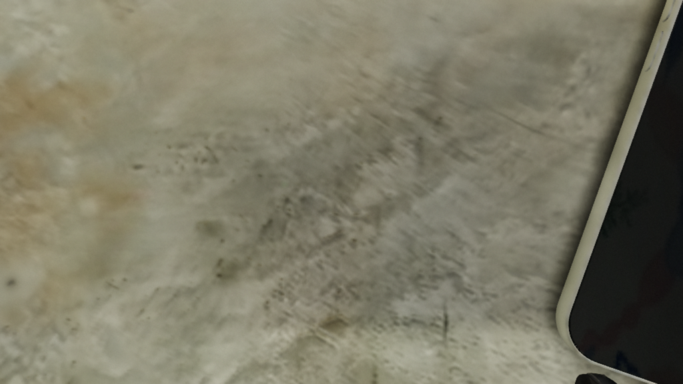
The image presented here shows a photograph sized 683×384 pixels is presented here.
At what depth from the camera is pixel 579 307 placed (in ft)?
0.44

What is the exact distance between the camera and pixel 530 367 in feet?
0.47

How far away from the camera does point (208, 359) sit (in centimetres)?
14.4

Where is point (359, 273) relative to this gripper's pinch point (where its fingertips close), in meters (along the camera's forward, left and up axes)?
(0.045, -0.005, 0.019)

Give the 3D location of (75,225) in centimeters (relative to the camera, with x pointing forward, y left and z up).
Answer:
(14.5, 7.6, -1.0)

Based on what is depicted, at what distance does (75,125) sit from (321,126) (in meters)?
0.07

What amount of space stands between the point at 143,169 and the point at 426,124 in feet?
0.27

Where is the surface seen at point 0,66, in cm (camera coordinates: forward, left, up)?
(14.5, 9.8, 3.6)

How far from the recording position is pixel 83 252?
0.14 meters

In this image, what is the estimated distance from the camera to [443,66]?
0.471 ft

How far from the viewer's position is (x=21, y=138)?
145 mm

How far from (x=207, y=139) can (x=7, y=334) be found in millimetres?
80

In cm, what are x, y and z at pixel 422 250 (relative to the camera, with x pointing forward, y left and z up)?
(14.4, -2.3, -1.7)

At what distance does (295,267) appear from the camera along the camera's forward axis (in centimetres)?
14.4

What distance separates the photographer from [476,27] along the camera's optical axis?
0.14m

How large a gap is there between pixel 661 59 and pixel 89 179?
161mm

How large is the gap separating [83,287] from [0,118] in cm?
5.4

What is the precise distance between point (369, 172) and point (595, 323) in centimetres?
7.3

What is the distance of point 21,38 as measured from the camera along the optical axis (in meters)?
0.14

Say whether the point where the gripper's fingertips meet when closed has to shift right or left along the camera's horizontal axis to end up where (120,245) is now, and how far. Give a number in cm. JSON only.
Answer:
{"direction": "left", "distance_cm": 6.4}

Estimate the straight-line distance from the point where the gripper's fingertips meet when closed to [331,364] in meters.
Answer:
0.05
